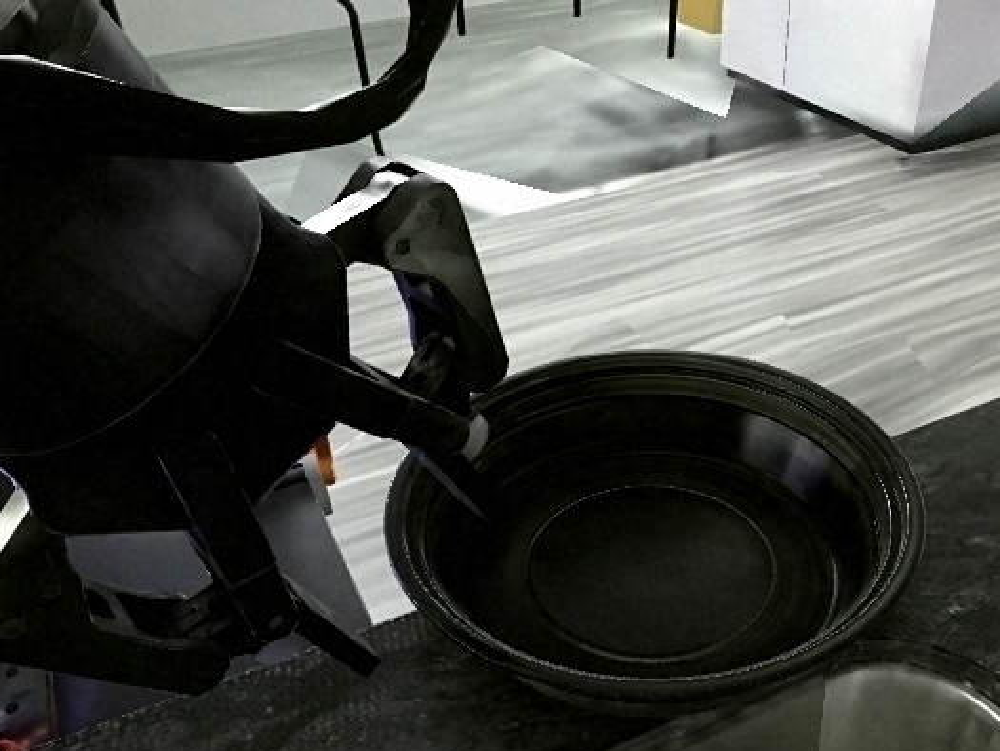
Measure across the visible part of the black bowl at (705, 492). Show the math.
Physical span ≈ 17.8 cm
Edge pixels: (383, 532), (925, 532)
Span in the image = 925 - 383 = 542 px
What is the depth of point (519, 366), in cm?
210.7
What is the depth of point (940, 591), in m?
0.341
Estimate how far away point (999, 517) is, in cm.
37.1
